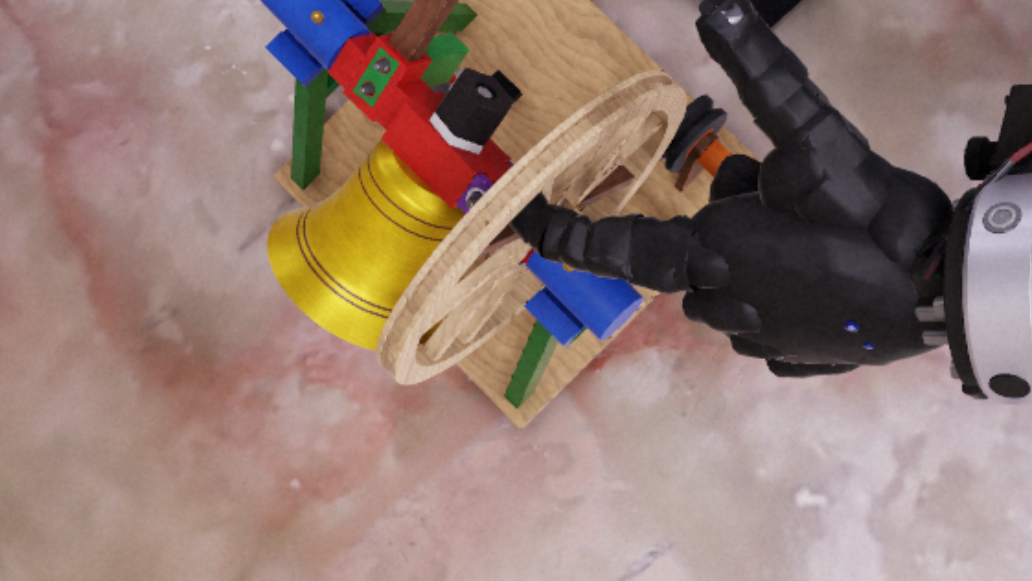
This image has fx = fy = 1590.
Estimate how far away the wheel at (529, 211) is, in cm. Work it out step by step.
True span ≈ 17.1 cm
Endpoints: (380, 364), (665, 73)
Apparent span = √((665 - 380)² + (364 - 73)²) = 407 px
Depth = focal length × true span / apparent span = 1590 × 17.1 / 407 = 66.8 cm
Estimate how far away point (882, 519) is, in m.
0.797
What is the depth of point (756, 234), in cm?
57.4
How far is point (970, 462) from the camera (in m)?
0.794
